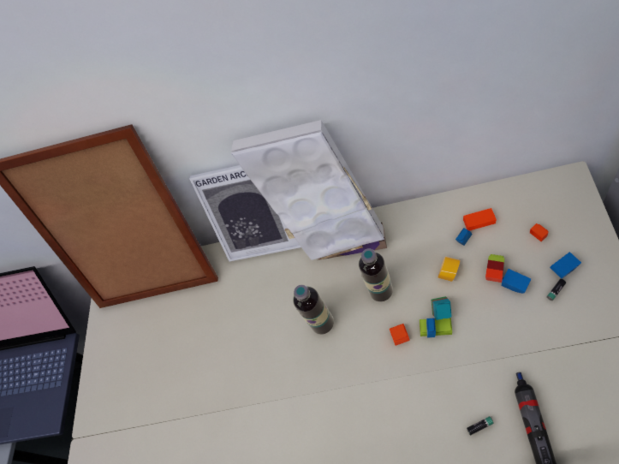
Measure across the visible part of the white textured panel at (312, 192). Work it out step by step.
Physical size ~ 17.3 cm
Opposite edges: (277, 213), (350, 170)
Size in pixels = sqrt((350 - 277)**2 + (213 - 170)**2) = 85 px
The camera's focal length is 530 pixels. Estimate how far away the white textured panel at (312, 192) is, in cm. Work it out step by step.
Distance = focal length * physical size / size in pixels = 530 * 17.3 / 85 = 107.9 cm
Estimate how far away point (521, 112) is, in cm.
106.2
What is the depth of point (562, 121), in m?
1.096
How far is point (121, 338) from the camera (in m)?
1.216
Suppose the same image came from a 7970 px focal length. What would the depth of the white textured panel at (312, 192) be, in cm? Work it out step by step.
Distance = focal length * physical size / size in pixels = 7970 * 17.3 / 85 = 1622.1 cm
